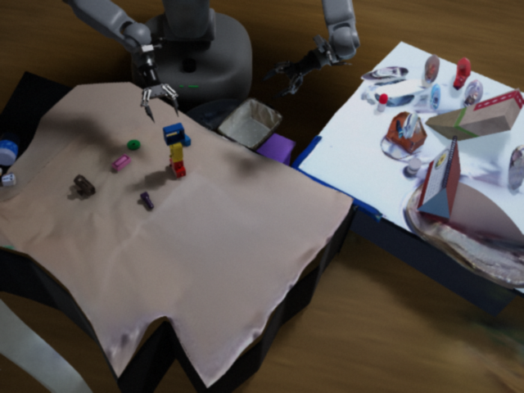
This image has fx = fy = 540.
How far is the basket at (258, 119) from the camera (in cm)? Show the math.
True size: about 18.8 cm
Edge pixels: (234, 109), (266, 141)
Apparent size = sqrt((266 - 234)^2 + (141 - 109)^2) = 45 px
Distance = focal length * true size / apparent size = 540 * 18.8 / 45 = 225.6 cm
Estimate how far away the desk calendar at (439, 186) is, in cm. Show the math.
True size: about 26.8 cm
Edge pixels: (433, 214), (450, 143)
Apparent size = sqrt((450 - 433)^2 + (214 - 143)^2) = 73 px
Distance = focal length * true size / apparent size = 540 * 26.8 / 73 = 198.2 cm
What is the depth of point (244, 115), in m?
2.292
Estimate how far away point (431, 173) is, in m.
1.995
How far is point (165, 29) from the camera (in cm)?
233.0
